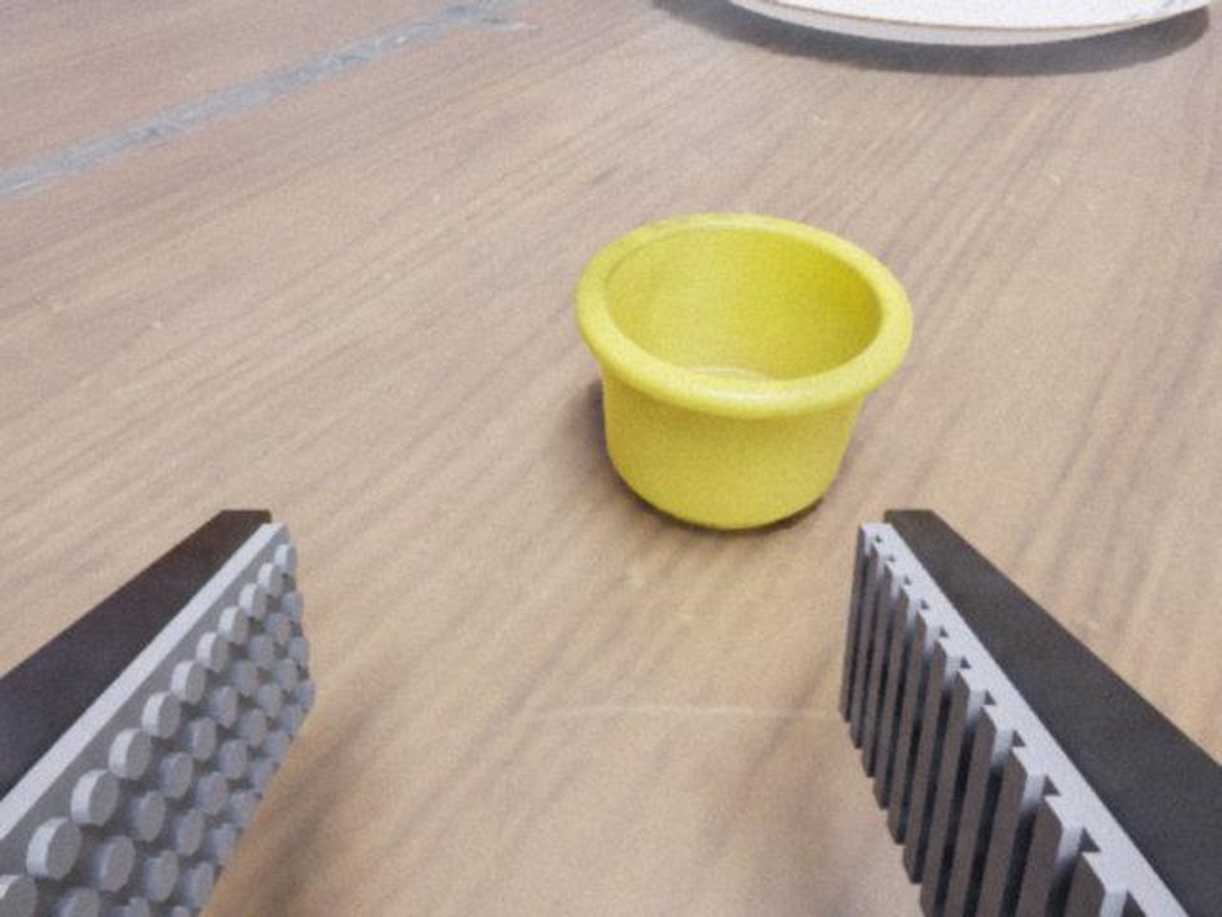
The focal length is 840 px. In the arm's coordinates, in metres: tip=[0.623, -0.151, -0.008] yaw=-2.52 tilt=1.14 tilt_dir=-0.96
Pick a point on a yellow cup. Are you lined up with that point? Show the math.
Yellow cup: pixel (753, 396)
Going straight down, the gripper lands at: (584, 776)
Gap right in the image ≈ 0.024 m
Gap up in the image ≈ 0.038 m
Image right, in the arm's axes = (cos(yaw), sin(yaw)) = (cos(-2.52), sin(-2.52)) = (-0.813, -0.582)
Image up, in the arm's axes = (-sin(yaw), cos(yaw)) = (0.582, -0.813)
Move = gap right * image right + gap up * image up = 0.024 * (-0.813, -0.582) + 0.038 * (0.582, -0.813) = (0.003, -0.045) m
New position = tip + move = (0.623, -0.151) + (0.003, -0.045) = (0.626, -0.196) m
Length of the move = sqrt(0.003^2 + (-0.045)^2) = 0.045 m
Lined up (within 0.02 m)? 0.045 >= 0.02, so no
